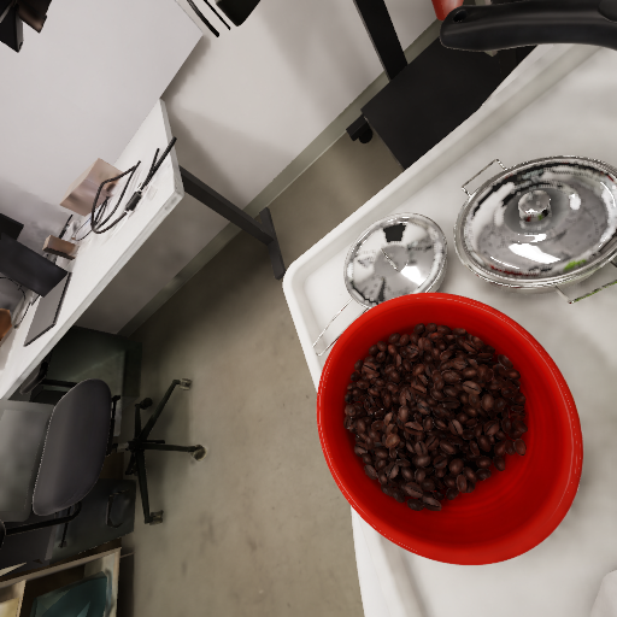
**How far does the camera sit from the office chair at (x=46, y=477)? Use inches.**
48.0 inches.

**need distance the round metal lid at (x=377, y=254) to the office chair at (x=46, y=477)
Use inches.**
65.8 inches.

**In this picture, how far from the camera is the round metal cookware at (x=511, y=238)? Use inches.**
7.9 inches.

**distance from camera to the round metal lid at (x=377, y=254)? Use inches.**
11.1 inches.

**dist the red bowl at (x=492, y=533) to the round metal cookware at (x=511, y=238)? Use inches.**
7.1 inches.

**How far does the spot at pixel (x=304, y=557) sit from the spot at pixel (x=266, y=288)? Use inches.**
44.6 inches.

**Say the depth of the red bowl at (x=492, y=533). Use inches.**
6.3 inches.

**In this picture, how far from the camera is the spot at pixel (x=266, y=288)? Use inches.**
61.8 inches.

